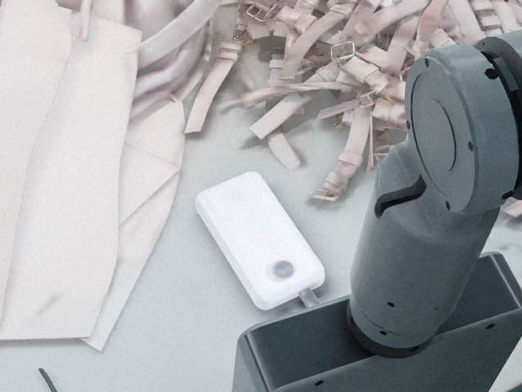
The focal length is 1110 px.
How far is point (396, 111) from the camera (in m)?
1.11
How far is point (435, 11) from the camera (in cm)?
110.6
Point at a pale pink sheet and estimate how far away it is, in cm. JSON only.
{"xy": [138, 241], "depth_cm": 108.8}
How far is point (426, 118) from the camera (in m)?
0.44
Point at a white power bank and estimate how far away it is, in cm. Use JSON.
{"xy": [283, 269], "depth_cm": 103.1}
